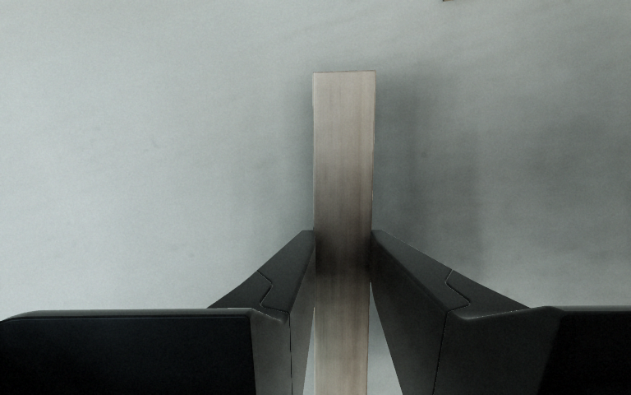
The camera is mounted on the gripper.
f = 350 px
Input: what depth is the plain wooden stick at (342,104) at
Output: 9.8 cm.
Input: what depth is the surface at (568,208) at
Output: 13.9 cm.
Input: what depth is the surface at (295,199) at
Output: 13.5 cm.
